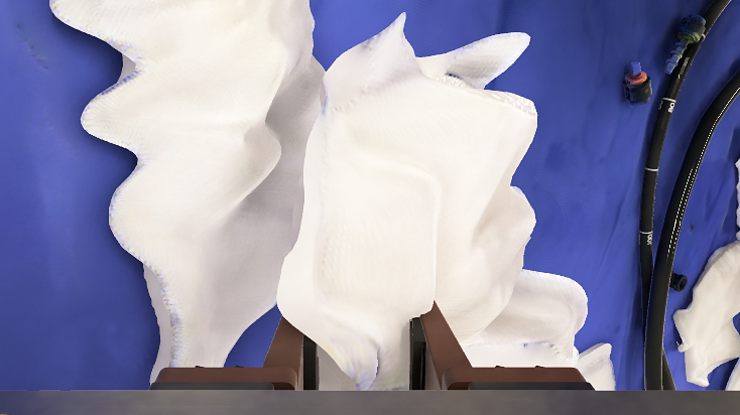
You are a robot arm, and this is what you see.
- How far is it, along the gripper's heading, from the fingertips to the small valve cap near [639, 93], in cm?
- 28.4cm in the pointing direction.
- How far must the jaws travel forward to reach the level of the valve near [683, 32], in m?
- About 0.310m along the axis.
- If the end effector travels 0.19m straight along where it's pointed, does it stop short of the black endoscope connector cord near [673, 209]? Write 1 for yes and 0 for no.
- 1
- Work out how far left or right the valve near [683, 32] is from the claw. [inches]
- It's 9.2in right.
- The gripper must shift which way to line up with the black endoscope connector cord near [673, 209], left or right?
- I'm going with right.
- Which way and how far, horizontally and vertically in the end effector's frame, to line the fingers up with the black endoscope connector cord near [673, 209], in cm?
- The sideways and vertical offset from the gripper's axis to the black endoscope connector cord near [673, 209] is 24.9cm right and 5.0cm down.
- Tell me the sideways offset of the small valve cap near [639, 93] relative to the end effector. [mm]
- 197mm right to line up with the small valve cap near [639, 93].
